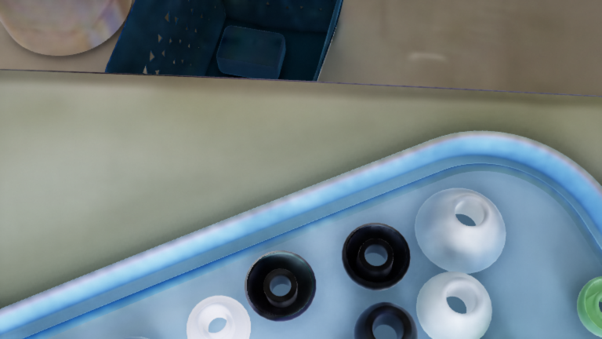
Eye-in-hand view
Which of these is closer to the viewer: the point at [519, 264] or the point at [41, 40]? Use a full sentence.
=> In this photo, of the point at [519, 264] and the point at [41, 40], the one closer to the camera is the point at [519, 264].
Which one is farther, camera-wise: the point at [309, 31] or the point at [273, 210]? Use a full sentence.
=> Given the point at [309, 31] and the point at [273, 210], the farther one from the lens is the point at [309, 31].
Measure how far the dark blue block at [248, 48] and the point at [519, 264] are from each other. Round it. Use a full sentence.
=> The distance from the dark blue block at [248, 48] to the point at [519, 264] is 93 cm.
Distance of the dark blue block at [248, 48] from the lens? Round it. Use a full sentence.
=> The dark blue block at [248, 48] has a depth from the camera of 104 cm.
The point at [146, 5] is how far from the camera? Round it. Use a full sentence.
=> The point at [146, 5] lies at roughly 88 cm from the camera.
